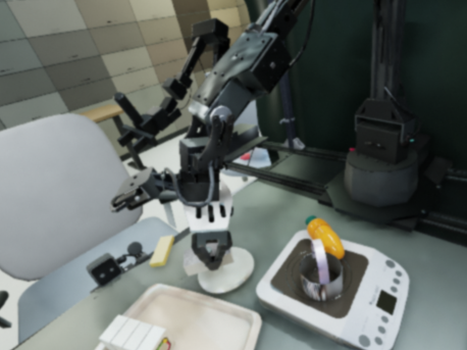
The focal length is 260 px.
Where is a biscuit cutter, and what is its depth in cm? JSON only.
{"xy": [314, 292], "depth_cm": 33.1}
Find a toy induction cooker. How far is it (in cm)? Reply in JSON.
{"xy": [376, 290], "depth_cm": 34.2}
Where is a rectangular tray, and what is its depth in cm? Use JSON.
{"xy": [224, 341], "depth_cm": 35.1}
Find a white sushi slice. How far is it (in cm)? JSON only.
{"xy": [118, 322], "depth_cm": 36.4}
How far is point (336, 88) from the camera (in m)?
0.639
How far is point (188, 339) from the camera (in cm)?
36.4
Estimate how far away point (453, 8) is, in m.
0.503
